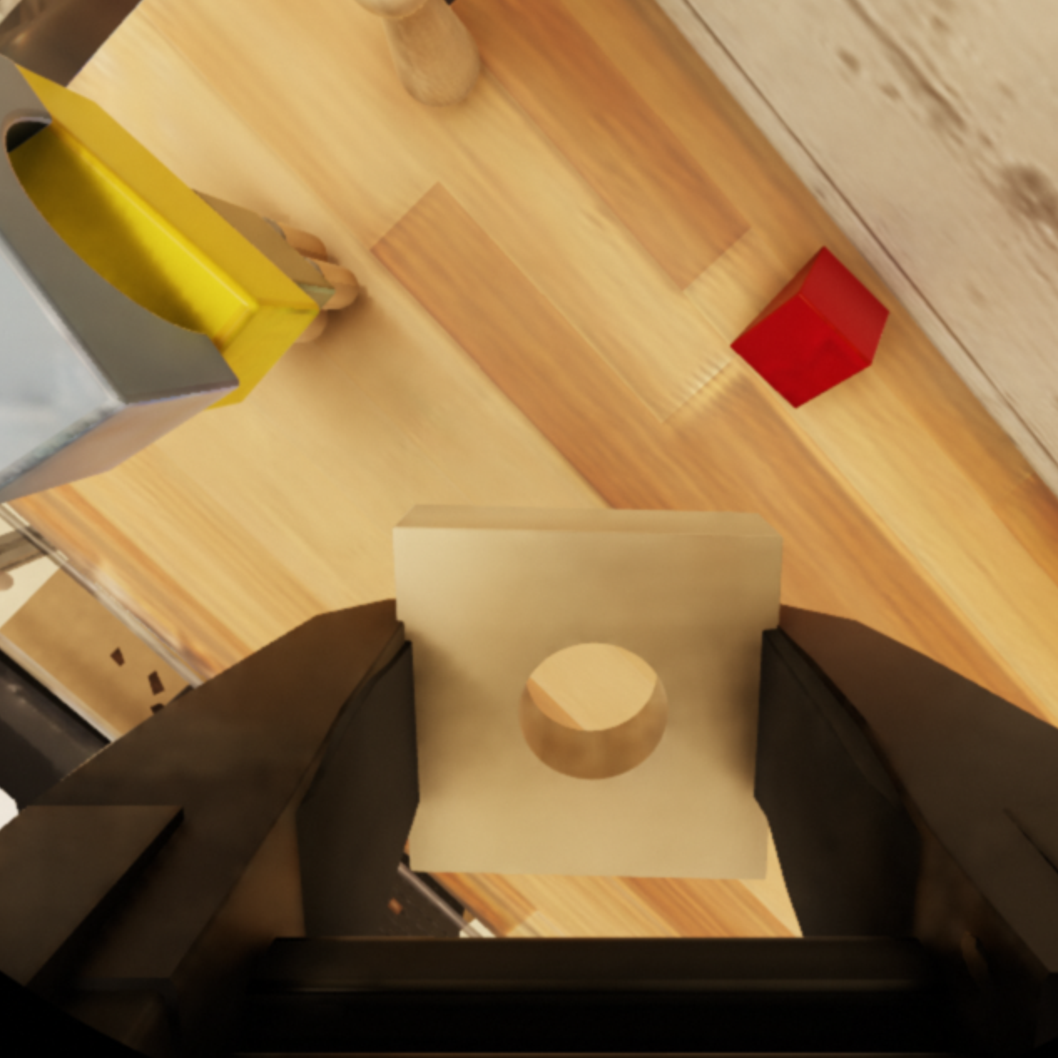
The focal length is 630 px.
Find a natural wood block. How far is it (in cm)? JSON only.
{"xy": [587, 589], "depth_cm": 6.9}
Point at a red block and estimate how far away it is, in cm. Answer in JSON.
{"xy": [808, 320], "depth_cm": 17.5}
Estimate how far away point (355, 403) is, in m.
0.195
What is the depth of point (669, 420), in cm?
19.7
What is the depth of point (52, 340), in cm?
7.7
